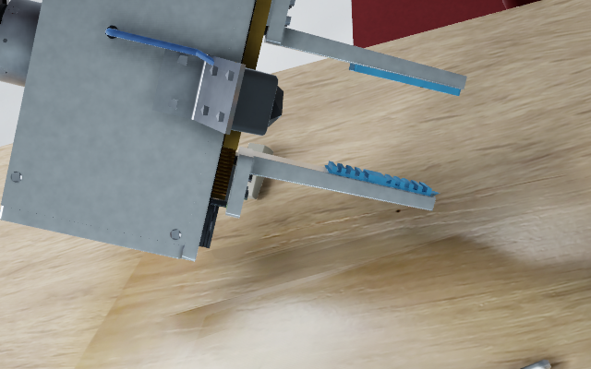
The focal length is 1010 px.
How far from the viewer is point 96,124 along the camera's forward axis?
411mm

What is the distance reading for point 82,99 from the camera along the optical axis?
410mm

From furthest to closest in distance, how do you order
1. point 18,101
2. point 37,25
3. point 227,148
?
point 18,101 > point 227,148 > point 37,25

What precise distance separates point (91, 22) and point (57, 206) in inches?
3.00

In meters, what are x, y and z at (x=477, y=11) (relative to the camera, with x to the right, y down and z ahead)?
(0.186, -0.177, 1.034)

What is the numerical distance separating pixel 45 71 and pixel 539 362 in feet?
0.78

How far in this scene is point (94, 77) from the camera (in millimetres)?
409

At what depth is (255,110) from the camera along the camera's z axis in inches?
15.22

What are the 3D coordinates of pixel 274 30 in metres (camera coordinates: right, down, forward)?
(-0.008, -0.063, 0.413)

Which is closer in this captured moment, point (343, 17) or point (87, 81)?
point (87, 81)

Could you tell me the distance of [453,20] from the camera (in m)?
1.04

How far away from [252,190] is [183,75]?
137mm

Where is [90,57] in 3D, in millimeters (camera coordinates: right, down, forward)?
(-83, -51, 408)

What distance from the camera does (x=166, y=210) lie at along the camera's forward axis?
418mm

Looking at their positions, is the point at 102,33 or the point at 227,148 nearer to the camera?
the point at 102,33

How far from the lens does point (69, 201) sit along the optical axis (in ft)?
1.36

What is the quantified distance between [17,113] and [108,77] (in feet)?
4.61

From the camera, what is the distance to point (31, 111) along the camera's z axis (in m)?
0.41

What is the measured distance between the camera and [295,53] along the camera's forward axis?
1.54 meters

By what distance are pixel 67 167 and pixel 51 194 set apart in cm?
1.3

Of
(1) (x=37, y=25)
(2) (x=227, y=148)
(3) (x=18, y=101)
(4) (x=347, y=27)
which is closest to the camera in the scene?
(1) (x=37, y=25)

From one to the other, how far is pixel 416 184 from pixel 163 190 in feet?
0.36

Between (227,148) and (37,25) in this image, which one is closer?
(37,25)
